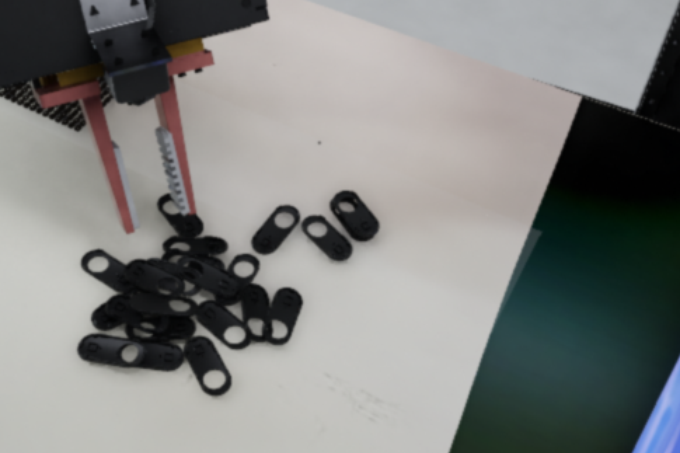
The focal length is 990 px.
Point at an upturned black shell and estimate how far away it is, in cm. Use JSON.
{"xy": [152, 305], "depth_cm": 46.5}
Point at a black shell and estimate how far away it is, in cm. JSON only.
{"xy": [194, 225], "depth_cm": 50.8}
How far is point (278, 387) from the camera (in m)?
0.447
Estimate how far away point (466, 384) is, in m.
0.453
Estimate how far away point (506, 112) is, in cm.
58.0
